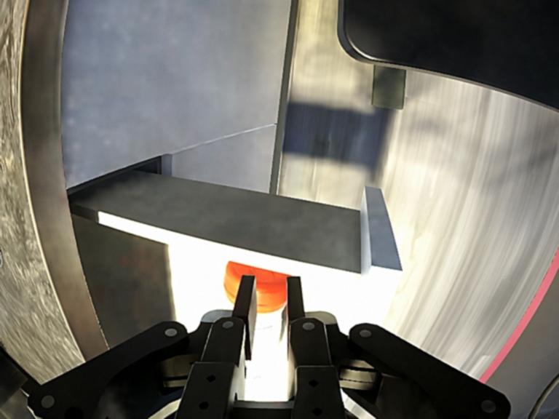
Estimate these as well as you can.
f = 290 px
[request] Where is the spot at pixel column 63, row 339 left-right relative to the gripper fingers, and how far? Answer in a sentence.
[reply] The left/right gap between the gripper fingers and the spot at pixel column 63, row 339 measures 21.3 cm left.
[request] Could you work out the full three-part move from my fingertips to the spot at pixel column 122, row 40? Answer in a sentence.
[reply] The displacement from the fingertips to the spot at pixel column 122, row 40 in the end-effector frame is 14.3 cm left, 17.6 cm up and 12.2 cm forward.
[request] Wrist camera view: which way, up or down, to aim the gripper at the spot at pixel column 63, row 339? Answer in a sentence.
[reply] In the camera picture, the vertical way to aim at the spot at pixel column 63, row 339 is down.
[request] Please estimate the fingertips' distance from the spot at pixel column 67, row 361. Reply in plain English.
[reply] Straight-line range from the fingertips to the spot at pixel column 67, row 361: 29.1 cm.
[request] In gripper-forward terms, how far away is the spot at pixel column 63, row 339 from the tips? Answer in a sentence.
[reply] The spot at pixel column 63, row 339 lies ahead of the gripper tips, along the gripper axis, by 5.1 cm.
